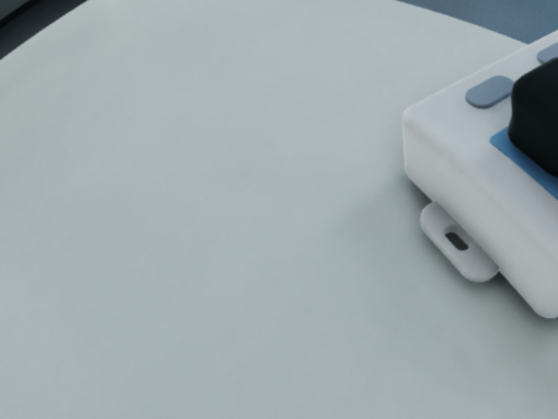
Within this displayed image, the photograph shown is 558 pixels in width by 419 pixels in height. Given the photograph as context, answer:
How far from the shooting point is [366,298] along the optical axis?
0.439 feet

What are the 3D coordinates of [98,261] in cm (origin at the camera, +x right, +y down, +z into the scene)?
(-7.6, 2.2, 17.2)

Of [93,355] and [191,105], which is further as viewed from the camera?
[191,105]

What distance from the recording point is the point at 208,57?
257mm

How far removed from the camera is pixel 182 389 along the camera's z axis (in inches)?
5.03

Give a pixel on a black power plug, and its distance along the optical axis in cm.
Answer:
[549,114], 9.6 cm

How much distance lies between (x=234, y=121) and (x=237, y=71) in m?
0.045

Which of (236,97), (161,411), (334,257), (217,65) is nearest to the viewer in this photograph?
(161,411)

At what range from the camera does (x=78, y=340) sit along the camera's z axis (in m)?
0.148

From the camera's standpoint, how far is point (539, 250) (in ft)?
0.325

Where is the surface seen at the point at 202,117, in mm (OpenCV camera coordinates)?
(-39, -47, 217)

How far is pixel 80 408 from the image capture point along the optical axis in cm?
13.0

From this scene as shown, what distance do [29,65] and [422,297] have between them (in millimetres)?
404

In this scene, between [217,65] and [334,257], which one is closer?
[334,257]

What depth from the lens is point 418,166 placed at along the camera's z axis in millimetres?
144

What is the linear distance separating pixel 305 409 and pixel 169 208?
0.102m

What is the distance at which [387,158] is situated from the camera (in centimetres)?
16.9

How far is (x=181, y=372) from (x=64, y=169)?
14.7cm
